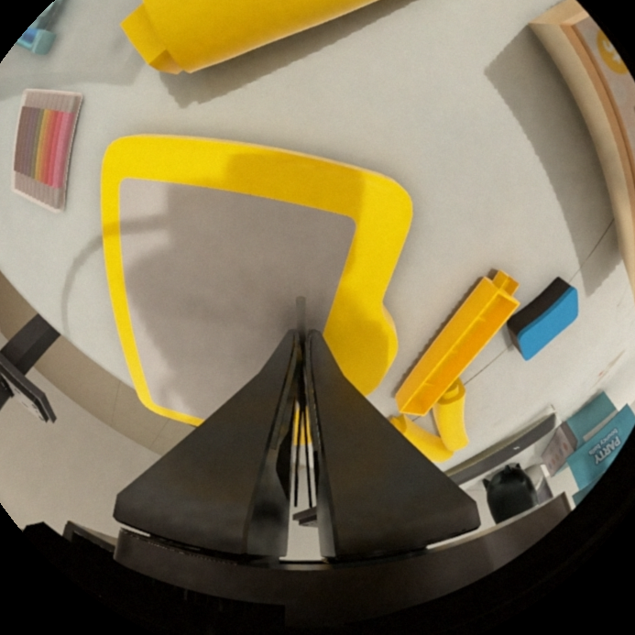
Q1. What side-to-side motion aligns the claw with the blue eraser at (560, 301)? Measure in inches. Just the number. Use signs: + is right.
A1. 5.6

Q2. what's the forward distance to the blue eraser at (560, 301) from the fingertips along the gripper's axis
Measure in inches. Just the number.
A2. 0.3

